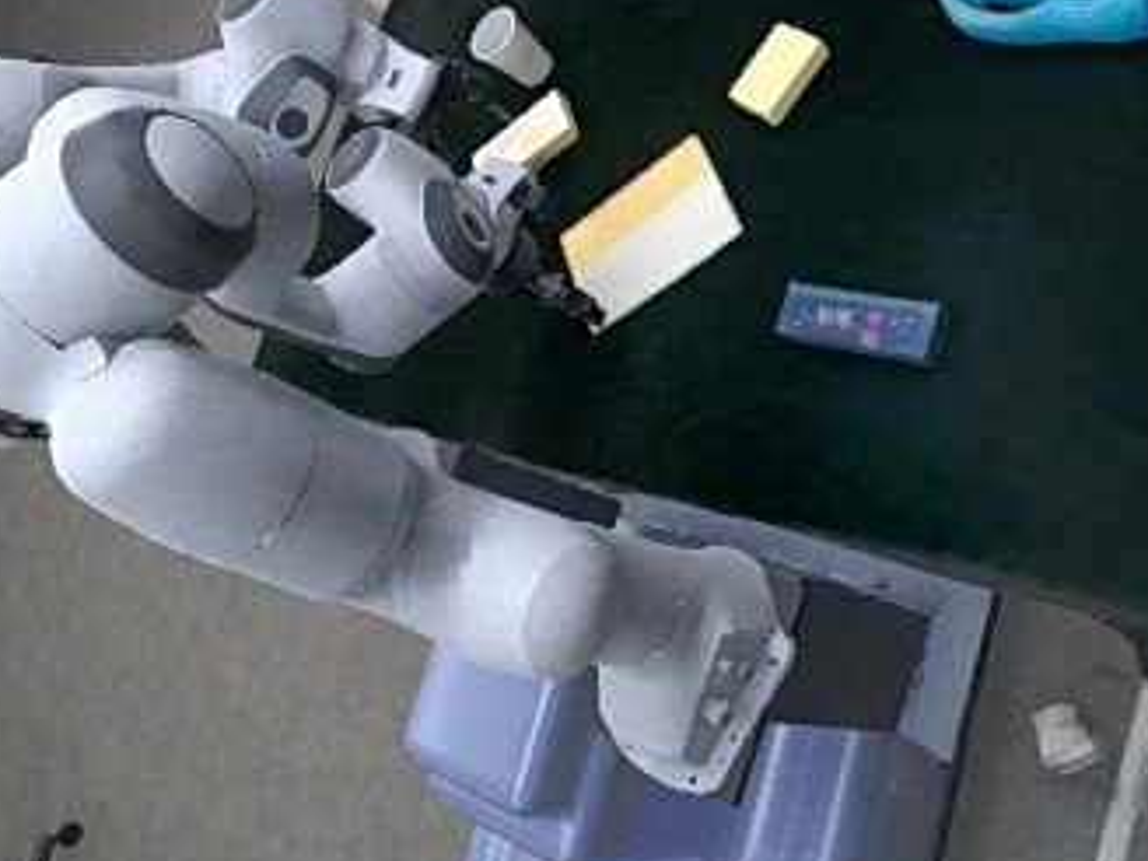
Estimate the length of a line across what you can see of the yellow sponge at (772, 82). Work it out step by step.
Physical span ≈ 10.2 cm
Endpoints: (752, 111), (806, 35)
Span in the image = √((806 − 752)² + (111 − 35)²) = 93 px
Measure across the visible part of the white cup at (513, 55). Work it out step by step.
Physical span ≈ 10.7 cm
Endpoints: (480, 21), (538, 80)
Span in the image = √((538 − 480)² + (80 − 21)²) = 83 px
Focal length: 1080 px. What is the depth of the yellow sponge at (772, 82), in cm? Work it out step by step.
Distance from the camera = focal length × physical span ÷ span in the image = 1080 × 10.2 ÷ 93 = 118.5 cm
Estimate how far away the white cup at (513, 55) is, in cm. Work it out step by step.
Distance from the camera = focal length × physical span ÷ span in the image = 1080 × 10.7 ÷ 83 = 139.2 cm
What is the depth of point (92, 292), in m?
0.538
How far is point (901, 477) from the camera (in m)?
0.985
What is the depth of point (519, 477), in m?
1.400
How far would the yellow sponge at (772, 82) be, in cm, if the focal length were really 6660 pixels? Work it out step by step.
Distance from the camera = focal length × physical span ÷ span in the image = 6660 × 10.2 ÷ 93 = 730.5 cm
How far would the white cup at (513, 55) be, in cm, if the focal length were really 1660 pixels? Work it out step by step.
Distance from the camera = focal length × physical span ÷ span in the image = 1660 × 10.7 ÷ 83 = 214.0 cm
